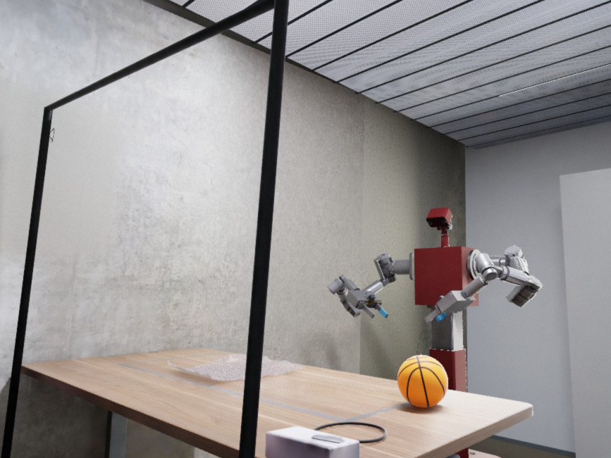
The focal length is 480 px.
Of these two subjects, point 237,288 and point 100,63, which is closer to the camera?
point 100,63

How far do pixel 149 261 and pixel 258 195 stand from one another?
2.269 feet

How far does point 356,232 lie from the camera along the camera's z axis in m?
3.075

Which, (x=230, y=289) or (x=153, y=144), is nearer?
(x=153, y=144)

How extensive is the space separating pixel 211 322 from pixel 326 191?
3.526ft

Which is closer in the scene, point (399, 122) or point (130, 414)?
point (130, 414)

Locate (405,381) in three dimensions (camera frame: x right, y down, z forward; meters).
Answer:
(0.236, 0.360, 1.125)

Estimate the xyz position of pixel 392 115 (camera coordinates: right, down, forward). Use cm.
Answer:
(63.4, -82.0, 343.6)

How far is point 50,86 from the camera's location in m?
1.849

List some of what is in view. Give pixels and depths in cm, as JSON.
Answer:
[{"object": "white box", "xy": [299, 444], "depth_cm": 73.5}, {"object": "bubble wrap sheet", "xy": [233, 364], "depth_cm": 171.9}, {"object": "orange ball", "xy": [413, 385], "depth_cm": 111.0}]

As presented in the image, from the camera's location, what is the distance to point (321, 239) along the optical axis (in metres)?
2.843

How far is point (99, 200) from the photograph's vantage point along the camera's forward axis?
1.953 meters

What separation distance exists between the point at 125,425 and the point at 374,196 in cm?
202.5

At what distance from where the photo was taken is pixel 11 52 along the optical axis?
1746 mm

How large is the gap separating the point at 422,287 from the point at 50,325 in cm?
165.7

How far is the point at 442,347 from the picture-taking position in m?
2.330

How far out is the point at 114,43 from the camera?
2033mm

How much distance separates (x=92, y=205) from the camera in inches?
76.16
